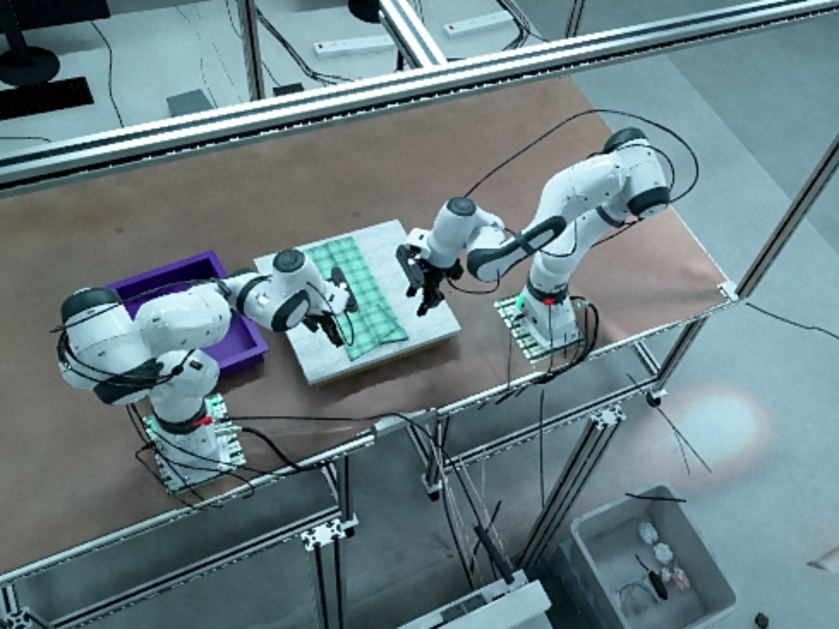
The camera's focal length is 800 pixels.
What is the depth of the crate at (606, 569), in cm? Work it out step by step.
True span ≈ 39.6 cm
Edges: (595, 598), (705, 537)
Apparent span = √((705 - 595)² + (598 - 537)²) = 126 px
Depth = focal length · true span / apparent span = 800 · 39.6 / 126 = 251.4 cm
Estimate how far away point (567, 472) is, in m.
2.111
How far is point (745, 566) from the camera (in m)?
2.909
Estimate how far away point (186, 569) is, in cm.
242.0
